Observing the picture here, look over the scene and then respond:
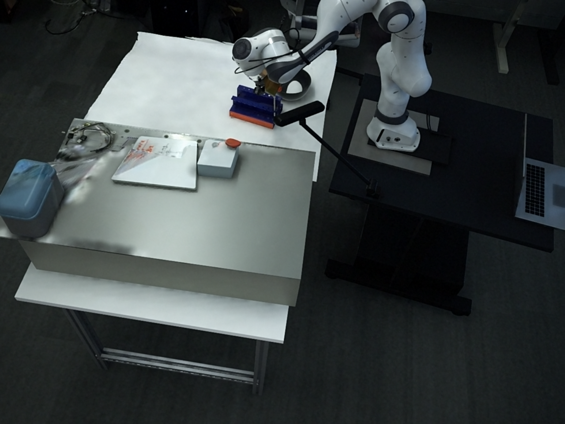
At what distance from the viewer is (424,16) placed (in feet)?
5.777

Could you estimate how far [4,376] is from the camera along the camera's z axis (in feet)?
7.897

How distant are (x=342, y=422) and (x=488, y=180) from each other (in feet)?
4.019

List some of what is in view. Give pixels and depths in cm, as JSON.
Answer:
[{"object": "small rectangular box", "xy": [218, 160], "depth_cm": 172.7}, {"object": "laptop computer", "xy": [547, 187], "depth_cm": 215.9}, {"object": "blue container", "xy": [22, 196], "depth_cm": 151.2}, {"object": "white rectangular slab", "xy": [171, 164], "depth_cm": 176.5}, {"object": "black cable", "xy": [83, 137], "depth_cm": 181.4}]

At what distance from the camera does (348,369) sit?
8.315 feet

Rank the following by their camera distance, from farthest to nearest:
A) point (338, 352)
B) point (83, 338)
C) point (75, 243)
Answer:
point (338, 352)
point (83, 338)
point (75, 243)

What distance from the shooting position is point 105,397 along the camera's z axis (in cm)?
238.6

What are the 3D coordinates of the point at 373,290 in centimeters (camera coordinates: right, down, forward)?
(46.9, 40.8, 278.3)

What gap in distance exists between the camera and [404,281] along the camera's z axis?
2587 mm

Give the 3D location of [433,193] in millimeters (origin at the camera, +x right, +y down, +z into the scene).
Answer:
(595, -74, 2121)

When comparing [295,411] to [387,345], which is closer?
[295,411]

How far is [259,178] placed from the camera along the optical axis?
177.6cm

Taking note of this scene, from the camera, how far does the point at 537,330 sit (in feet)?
8.921

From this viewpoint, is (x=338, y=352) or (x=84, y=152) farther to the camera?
(x=338, y=352)

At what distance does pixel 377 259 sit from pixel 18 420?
1758 millimetres

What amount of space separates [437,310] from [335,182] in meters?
1.055

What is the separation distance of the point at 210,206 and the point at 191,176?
126 mm

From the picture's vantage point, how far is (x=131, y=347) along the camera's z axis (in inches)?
99.30
